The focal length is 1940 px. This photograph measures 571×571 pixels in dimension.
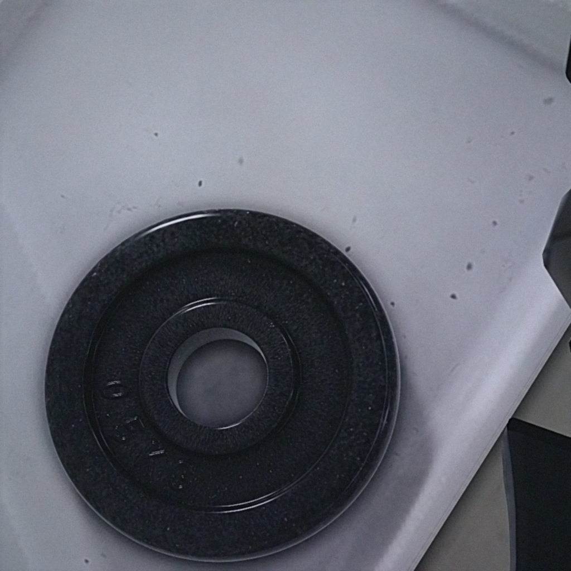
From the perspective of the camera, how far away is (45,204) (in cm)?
54.3

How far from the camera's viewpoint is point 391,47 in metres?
0.543

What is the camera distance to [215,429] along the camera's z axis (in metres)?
0.505

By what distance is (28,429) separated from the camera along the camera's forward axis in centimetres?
52.7

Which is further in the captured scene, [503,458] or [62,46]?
[62,46]

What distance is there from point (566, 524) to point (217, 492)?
232 millimetres

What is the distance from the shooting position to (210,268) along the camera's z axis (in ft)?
1.704

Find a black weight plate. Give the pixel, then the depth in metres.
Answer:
[298, 290], 0.515 metres

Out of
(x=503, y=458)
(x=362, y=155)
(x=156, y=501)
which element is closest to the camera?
(x=503, y=458)

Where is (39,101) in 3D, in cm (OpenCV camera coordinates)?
(-7.0, -5.2, 55.1)

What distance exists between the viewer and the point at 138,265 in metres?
0.519

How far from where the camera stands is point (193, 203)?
53.8 centimetres

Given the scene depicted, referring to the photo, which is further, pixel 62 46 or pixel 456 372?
pixel 62 46

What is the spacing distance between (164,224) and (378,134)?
0.065m

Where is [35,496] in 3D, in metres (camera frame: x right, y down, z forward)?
(-0.067, 0.056, 0.522)

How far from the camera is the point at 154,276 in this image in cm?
52.1

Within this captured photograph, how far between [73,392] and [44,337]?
2.7cm

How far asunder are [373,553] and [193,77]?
14.4 centimetres
